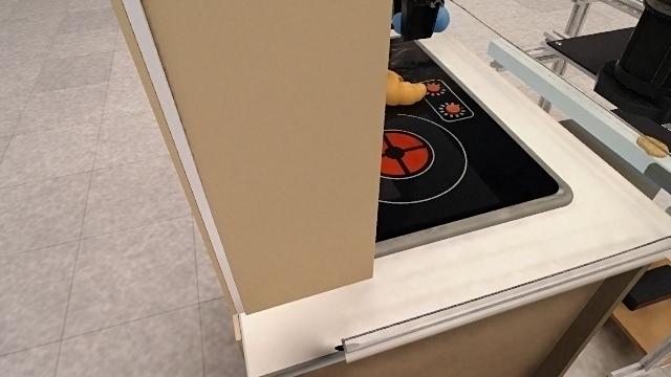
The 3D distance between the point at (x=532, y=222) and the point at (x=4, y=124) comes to 1913 millimetres.
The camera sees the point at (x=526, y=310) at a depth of 306 millimetres.
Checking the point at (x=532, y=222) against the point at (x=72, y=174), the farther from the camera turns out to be the point at (x=72, y=174).
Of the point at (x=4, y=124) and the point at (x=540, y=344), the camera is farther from the point at (x=4, y=124).
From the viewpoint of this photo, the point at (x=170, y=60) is 126 millimetres away.
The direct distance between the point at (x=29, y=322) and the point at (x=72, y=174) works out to 539 millimetres.
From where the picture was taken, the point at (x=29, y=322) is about 973 millimetres away.
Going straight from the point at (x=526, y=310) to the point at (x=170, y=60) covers 293 millimetres.
